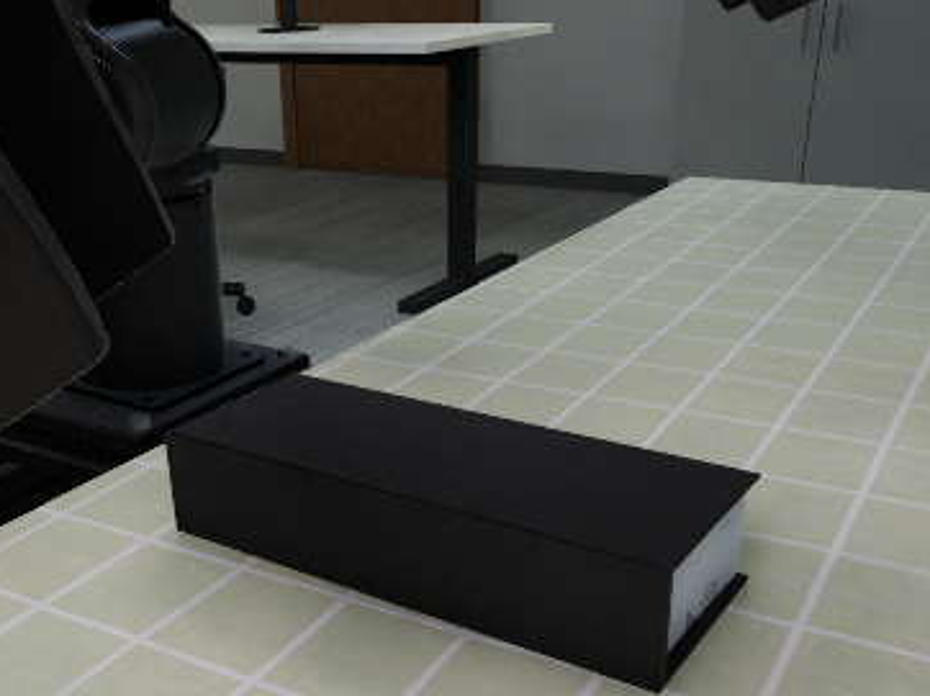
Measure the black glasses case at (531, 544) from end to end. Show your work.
Physical span ≈ 17.9 cm
Endpoints: (167, 466), (739, 589)
Span in pixels = √((739 − 167)² + (589 − 466)²) = 585 px
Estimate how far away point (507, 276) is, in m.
0.644
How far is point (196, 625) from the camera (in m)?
0.314
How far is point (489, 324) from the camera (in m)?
0.560
